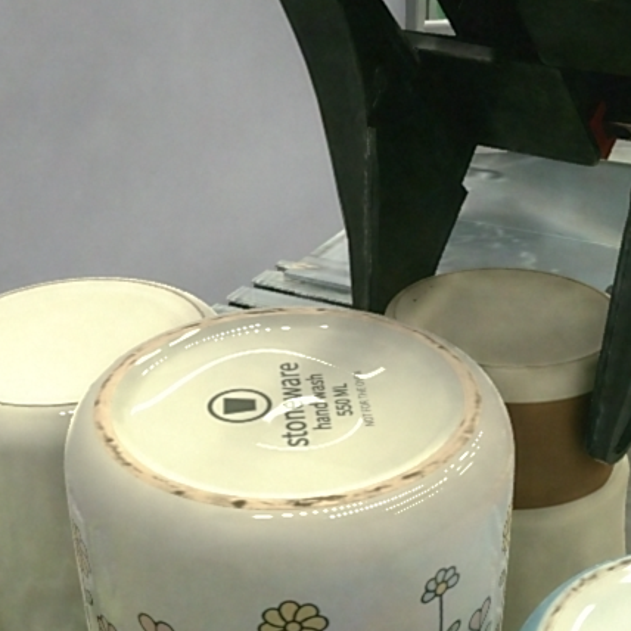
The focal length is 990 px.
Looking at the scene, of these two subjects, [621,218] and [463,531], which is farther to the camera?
[621,218]

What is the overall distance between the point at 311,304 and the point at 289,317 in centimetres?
38.8

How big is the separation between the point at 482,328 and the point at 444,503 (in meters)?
0.102

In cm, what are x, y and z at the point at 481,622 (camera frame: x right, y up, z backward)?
(3.1, -5.7, -18.1)

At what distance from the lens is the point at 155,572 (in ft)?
0.528

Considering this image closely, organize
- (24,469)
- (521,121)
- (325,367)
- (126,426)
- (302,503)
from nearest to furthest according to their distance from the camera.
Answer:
(302,503), (126,426), (325,367), (24,469), (521,121)

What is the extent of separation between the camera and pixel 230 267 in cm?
62.3

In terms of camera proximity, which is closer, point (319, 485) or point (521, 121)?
point (319, 485)

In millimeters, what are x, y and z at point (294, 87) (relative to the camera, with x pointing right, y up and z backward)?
(-14, 148, -651)

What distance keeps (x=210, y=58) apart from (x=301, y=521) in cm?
44.8

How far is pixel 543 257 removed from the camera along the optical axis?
0.653m

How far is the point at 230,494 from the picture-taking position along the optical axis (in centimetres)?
16.1

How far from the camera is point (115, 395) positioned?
0.624 ft

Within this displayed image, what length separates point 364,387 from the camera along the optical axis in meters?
0.195

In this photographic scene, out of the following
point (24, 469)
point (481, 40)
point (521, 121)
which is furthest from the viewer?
point (521, 121)

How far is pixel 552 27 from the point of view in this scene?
0.227 metres

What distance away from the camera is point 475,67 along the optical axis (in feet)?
0.856

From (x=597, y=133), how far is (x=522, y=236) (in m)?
0.420

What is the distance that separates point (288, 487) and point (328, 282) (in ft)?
1.518

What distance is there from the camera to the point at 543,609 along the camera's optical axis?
180mm

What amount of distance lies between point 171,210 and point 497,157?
0.382 metres

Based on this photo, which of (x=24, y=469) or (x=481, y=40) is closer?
(x=24, y=469)

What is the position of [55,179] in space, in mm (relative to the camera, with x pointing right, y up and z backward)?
(-123, 65, -469)
